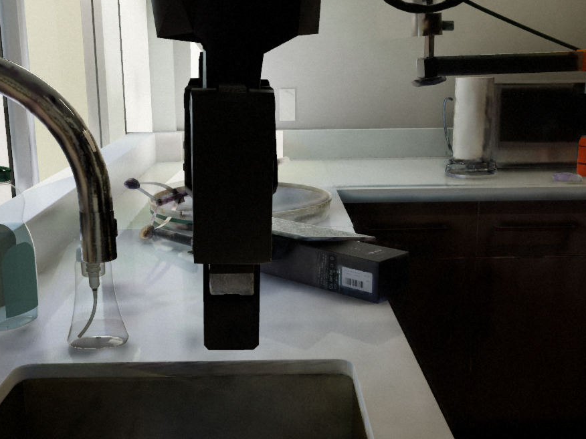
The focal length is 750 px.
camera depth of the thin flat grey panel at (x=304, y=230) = 127.2 centimeters
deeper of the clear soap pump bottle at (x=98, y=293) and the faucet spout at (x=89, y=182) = The clear soap pump bottle
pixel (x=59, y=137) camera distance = 57.9 centimeters
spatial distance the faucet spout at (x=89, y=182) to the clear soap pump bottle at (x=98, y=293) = 40.6 centimeters
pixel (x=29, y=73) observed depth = 57.5 centimeters
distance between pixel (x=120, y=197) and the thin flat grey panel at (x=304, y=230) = 91.0 centimeters
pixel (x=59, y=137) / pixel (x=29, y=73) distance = 5.4 centimeters
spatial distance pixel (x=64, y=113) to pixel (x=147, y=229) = 99.0 centimeters
